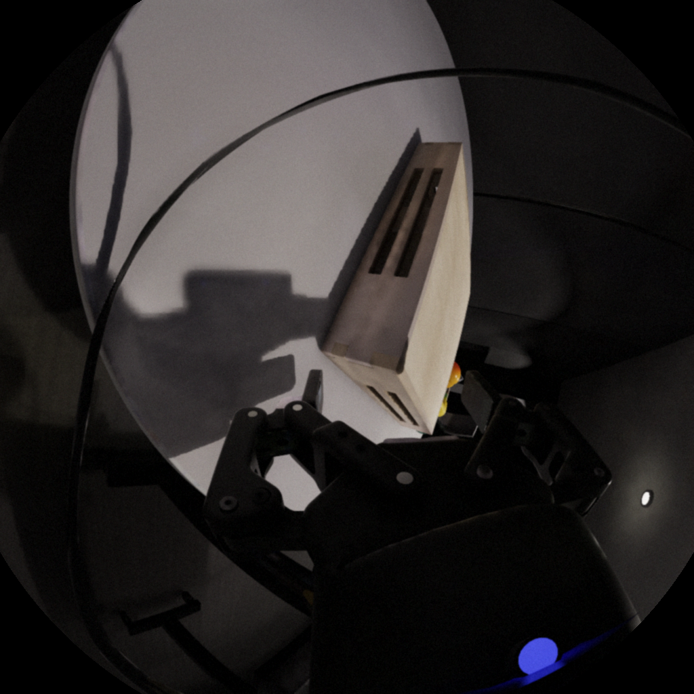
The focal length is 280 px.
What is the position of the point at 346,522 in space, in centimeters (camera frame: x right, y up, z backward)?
(0.0, -4.7, -6.4)

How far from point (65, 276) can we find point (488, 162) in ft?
4.498

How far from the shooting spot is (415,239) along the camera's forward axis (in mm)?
310

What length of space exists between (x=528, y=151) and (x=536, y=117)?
15.3 centimetres

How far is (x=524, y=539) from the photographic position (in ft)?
0.103

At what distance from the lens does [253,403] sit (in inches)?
5.44

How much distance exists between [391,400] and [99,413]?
83.6 cm

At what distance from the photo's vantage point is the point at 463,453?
0.089m

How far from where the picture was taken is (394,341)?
0.543 ft

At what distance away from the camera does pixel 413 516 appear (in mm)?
66

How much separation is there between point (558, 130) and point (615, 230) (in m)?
0.577

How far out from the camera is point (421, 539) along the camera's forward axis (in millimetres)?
39

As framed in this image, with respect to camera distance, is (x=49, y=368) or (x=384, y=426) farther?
(x=49, y=368)

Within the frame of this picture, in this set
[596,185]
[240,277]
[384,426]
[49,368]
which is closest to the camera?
[240,277]

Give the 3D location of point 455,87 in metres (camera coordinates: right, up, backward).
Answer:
(0.251, 0.603, -0.409)

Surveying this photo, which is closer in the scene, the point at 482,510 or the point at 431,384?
the point at 482,510

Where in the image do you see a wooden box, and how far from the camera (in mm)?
(391,358), 162 mm

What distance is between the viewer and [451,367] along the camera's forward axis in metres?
0.424
